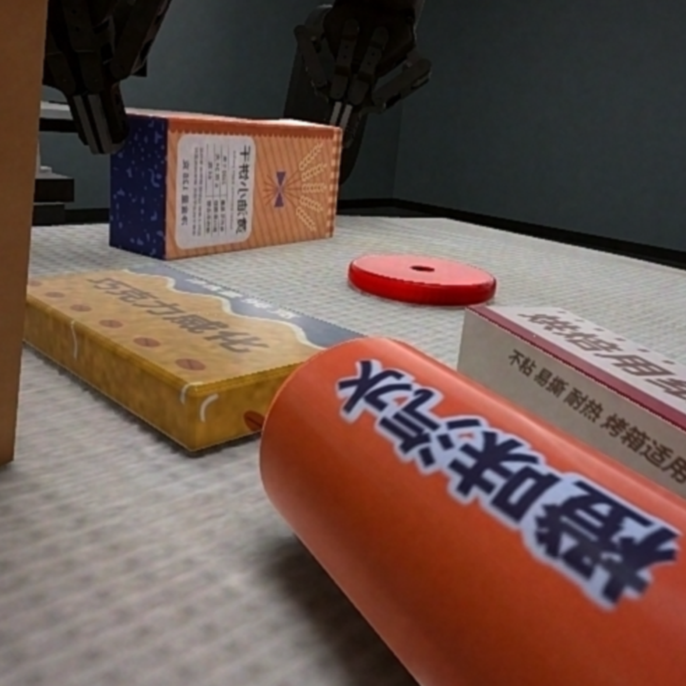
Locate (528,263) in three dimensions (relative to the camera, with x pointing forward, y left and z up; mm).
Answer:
(633, -154, 66)

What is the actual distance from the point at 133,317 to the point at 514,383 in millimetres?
147

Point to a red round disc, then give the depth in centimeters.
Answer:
[366,274], 46.3 centimeters

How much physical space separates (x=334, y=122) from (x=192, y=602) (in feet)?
1.788

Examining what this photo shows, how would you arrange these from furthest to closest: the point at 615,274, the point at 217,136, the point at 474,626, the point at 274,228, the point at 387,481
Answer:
the point at 615,274
the point at 274,228
the point at 217,136
the point at 387,481
the point at 474,626

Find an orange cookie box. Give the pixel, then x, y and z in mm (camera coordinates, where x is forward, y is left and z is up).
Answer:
[166, 165], at (480, 110, 111)

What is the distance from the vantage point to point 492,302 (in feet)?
1.578

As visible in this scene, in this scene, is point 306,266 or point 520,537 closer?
point 520,537

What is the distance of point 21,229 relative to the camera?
195mm

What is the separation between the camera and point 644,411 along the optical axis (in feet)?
0.645

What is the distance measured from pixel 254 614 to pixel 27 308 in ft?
0.640

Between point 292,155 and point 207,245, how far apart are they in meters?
0.108

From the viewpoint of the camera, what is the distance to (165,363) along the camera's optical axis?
251mm

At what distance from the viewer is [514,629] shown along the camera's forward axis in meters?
0.108

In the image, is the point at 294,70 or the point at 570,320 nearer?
the point at 570,320

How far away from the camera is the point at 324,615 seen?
171 millimetres

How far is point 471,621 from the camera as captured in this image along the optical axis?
0.114 m

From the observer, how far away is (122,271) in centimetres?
36.9

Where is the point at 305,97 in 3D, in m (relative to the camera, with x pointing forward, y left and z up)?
(2.299, 0.113, 0.737)
